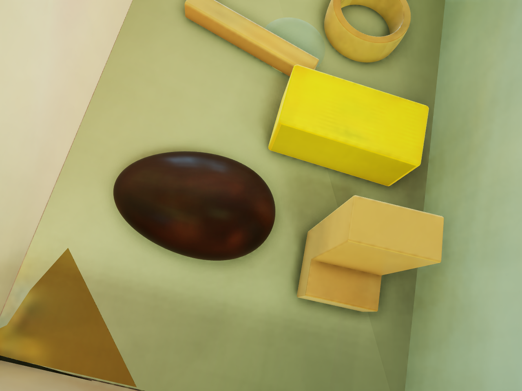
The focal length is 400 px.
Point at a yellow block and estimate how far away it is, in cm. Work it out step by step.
Location: (376, 141)
Endpoints: (279, 106), (422, 150)
Size in the image = √((422 - 279)² + (150 - 106)²) = 150 px
True size ≈ 6.1 cm
Distance from the camera = focal length × true size / size in the image = 400 × 6.1 / 150 = 16.3 cm
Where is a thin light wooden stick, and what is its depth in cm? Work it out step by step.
Location: (265, 49)
Endpoints: (242, 49), (256, 24)
Size in the image = √((256 - 242)² + (49 - 24)²) = 29 px
True size ≈ 1.4 cm
Distance from the camera = focal length × true size / size in the image = 400 × 1.4 / 29 = 19.3 cm
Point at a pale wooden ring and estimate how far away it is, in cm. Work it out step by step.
Location: (366, 49)
Endpoints: (325, 31), (406, 31)
Size in the image = 406 - 325 = 81 px
True size ≈ 3.9 cm
Distance from the camera = focal length × true size / size in the image = 400 × 3.9 / 81 = 19.3 cm
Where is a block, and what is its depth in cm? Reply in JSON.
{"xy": [361, 251], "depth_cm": 12.4}
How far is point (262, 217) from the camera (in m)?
0.139
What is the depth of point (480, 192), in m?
0.146
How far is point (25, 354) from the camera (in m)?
0.146
